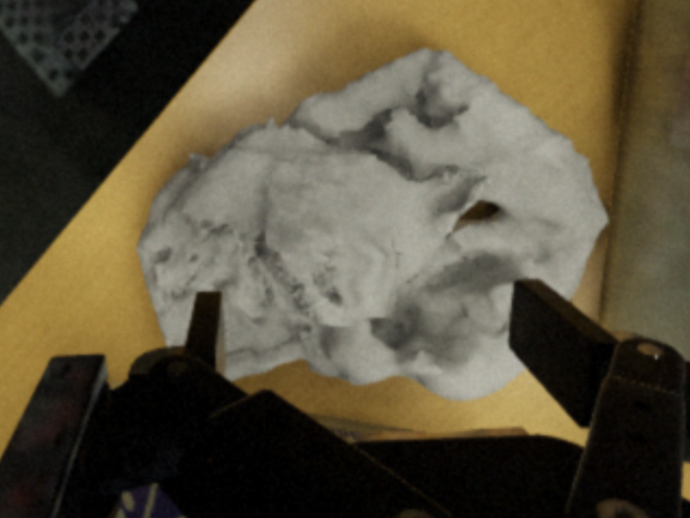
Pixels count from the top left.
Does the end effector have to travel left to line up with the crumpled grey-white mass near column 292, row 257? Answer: Yep.
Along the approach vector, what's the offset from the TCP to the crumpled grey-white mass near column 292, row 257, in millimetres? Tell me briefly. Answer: It's 70 millimetres.
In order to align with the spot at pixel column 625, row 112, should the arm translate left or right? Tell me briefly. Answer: right
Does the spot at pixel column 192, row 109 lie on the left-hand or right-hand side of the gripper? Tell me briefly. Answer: I'm going with left.
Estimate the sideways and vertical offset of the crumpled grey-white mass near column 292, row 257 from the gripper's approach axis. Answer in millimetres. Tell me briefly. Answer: Move the gripper 15 millimetres left and 13 millimetres down.
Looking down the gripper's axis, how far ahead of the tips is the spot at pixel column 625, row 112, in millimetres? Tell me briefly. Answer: Roughly 135 millimetres.
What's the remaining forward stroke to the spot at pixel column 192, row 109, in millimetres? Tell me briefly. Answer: Around 143 millimetres forward.
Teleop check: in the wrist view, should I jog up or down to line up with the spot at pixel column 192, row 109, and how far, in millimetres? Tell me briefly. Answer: Moving 43 millimetres up aligns it.
